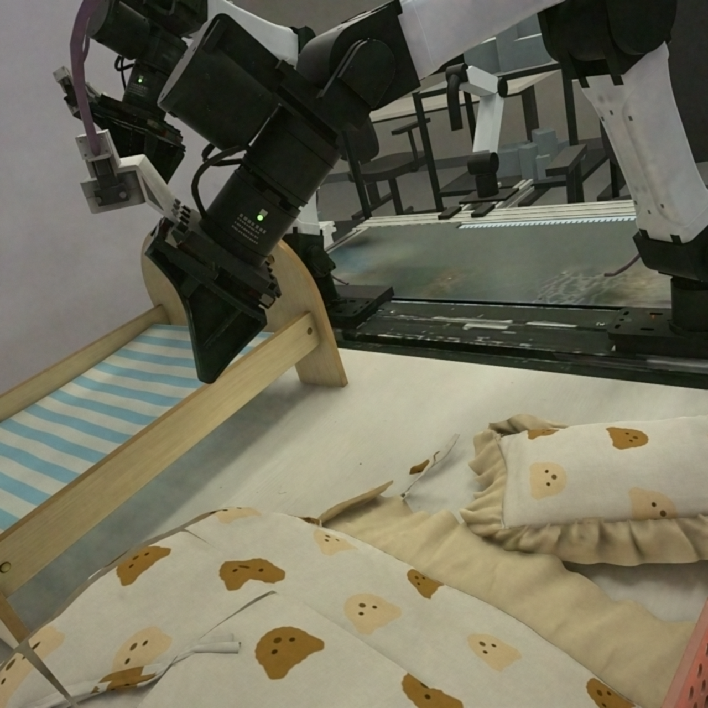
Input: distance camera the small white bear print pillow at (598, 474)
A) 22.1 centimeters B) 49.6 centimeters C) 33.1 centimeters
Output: B
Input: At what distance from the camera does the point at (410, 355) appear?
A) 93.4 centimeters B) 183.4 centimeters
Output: A
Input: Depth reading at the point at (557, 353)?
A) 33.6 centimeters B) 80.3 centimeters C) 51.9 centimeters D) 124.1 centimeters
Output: B
